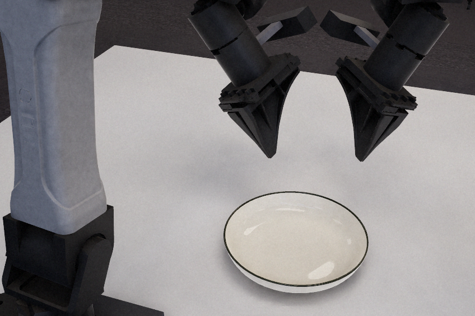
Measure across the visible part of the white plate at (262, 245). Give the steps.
Real size ≈ 18.0 cm
Edge pixels: (224, 242), (368, 242)
Apparent size = 368 − 224 = 144 px
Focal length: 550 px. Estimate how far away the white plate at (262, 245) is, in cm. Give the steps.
Distance from the camera = focal length × real size / apparent size = 550 × 18.0 / 144 = 68.8 cm
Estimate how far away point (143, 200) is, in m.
0.790
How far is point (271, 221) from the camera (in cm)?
74.9
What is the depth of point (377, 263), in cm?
70.3
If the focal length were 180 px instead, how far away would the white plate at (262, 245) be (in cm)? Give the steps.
Distance from the camera = focal length × real size / apparent size = 180 × 18.0 / 144 = 22.5 cm
